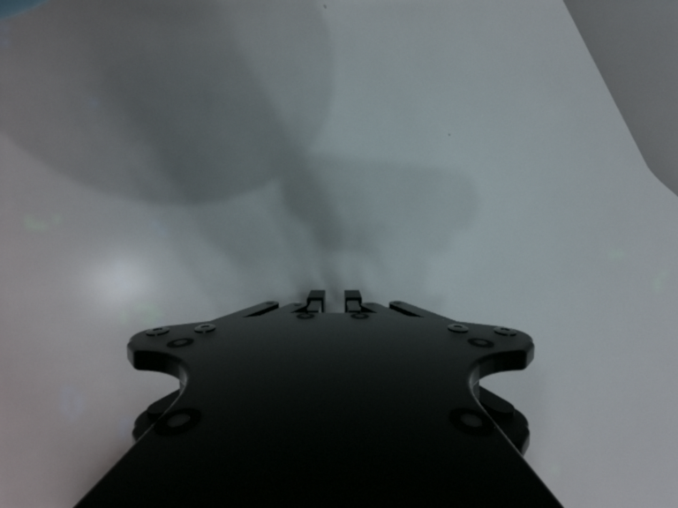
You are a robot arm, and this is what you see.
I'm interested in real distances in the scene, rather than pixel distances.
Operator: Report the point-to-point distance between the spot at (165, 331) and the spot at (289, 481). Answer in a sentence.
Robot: The spot at (165, 331) and the spot at (289, 481) sit about 5.3 centimetres from each other.
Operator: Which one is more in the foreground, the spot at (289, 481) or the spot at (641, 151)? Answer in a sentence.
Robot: Of the spot at (289, 481) and the spot at (641, 151), the shallower in depth is the spot at (289, 481).
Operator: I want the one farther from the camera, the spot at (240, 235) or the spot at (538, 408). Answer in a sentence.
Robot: In this photo, of the spot at (240, 235) and the spot at (538, 408), the more distant one is the spot at (538, 408).
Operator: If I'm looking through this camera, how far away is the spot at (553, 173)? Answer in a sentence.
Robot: The spot at (553, 173) is at a depth of 20.1 centimetres.
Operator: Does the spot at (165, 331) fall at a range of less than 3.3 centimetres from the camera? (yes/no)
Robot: no
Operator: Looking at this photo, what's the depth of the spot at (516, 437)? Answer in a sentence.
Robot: The image puts the spot at (516, 437) at a depth of 6.0 centimetres.
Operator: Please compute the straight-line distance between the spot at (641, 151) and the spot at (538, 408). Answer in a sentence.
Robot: Measured in 3D, the distance from the spot at (641, 151) to the spot at (538, 408) is 24.8 centimetres.
